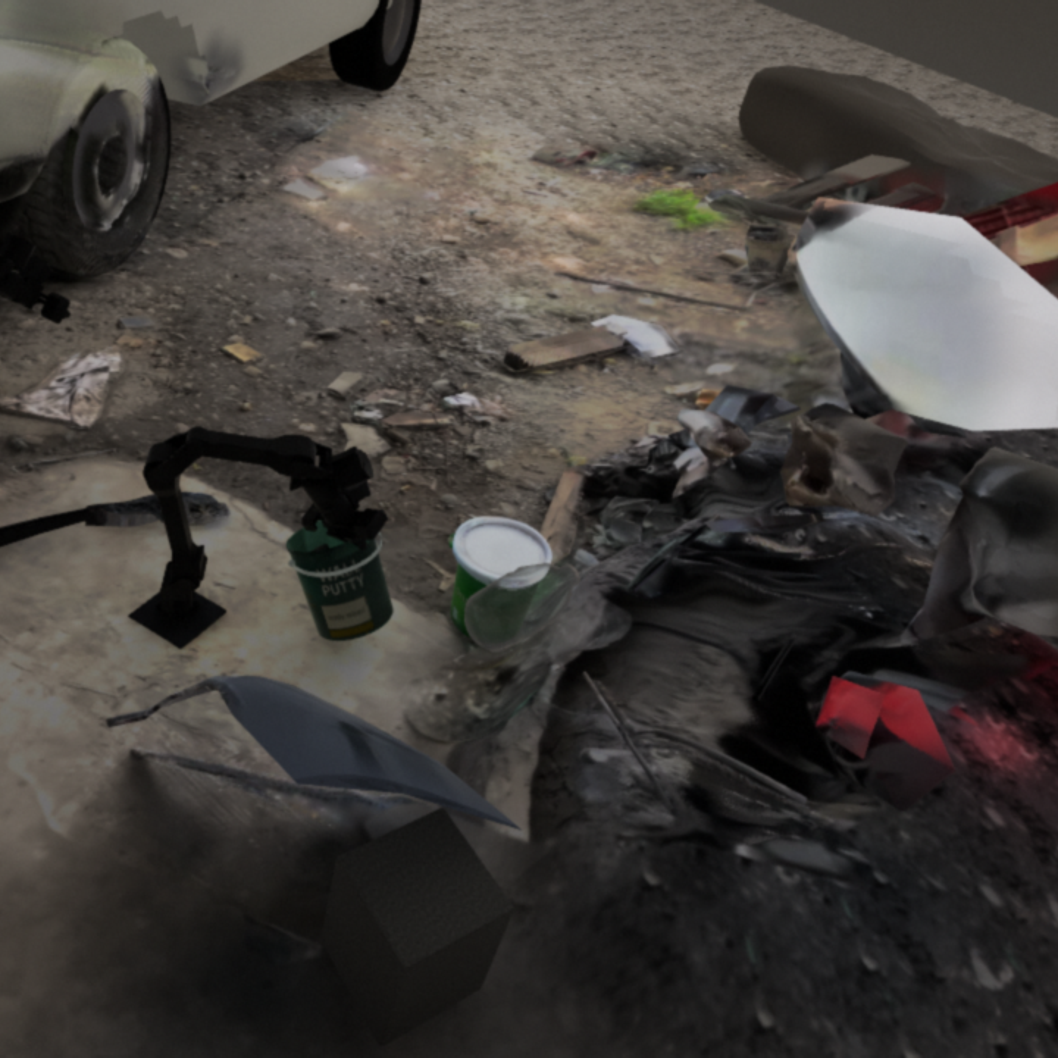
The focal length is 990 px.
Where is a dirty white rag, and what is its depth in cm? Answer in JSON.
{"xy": [81, 401], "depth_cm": 262.4}
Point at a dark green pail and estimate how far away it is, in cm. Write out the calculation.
Position in the image: (354, 603)
Edges: (301, 585), (383, 572)
Size in pixels = sqrt((383 - 301)^2 + (585 - 572)^2) = 83 px
True size: about 16.6 cm
Depth = focal length * true size / size in pixels = 990 * 16.6 / 83 = 198.0 cm
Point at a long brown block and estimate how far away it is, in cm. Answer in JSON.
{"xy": [557, 348], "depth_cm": 331.6}
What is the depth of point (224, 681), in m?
1.49
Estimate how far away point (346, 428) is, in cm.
277.5
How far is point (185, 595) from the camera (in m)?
1.96
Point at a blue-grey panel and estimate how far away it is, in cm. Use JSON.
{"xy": [285, 731], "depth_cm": 137.8}
